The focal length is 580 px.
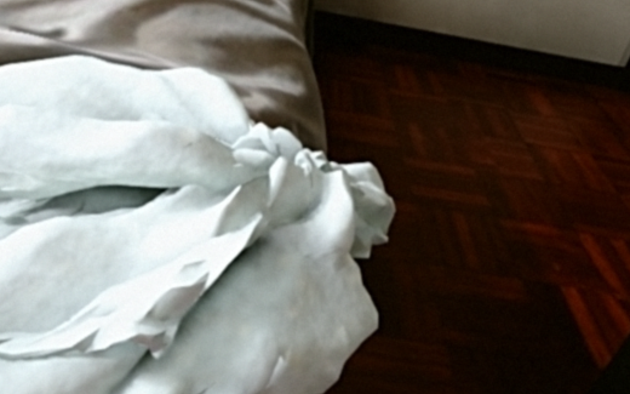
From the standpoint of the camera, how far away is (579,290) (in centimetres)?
81.1

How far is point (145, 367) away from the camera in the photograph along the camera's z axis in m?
0.084

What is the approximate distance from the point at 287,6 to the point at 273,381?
0.305 m

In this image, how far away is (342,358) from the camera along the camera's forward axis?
3.87 inches

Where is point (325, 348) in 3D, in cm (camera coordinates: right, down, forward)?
(0.1, 2.3, 9.6)

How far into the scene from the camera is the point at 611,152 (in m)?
1.155

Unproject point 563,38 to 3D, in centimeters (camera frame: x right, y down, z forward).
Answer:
(58.3, -37.9, 136.4)

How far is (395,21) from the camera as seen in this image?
1.337m

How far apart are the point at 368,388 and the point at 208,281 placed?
57.1 cm

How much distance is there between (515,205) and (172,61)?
820 mm

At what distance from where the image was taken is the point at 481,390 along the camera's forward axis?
25.60 inches

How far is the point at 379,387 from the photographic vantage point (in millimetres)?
626

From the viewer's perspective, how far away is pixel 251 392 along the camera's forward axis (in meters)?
0.087

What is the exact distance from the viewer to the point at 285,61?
11.00 inches

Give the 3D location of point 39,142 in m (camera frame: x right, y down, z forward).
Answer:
(-0.046, -0.009, 0.095)
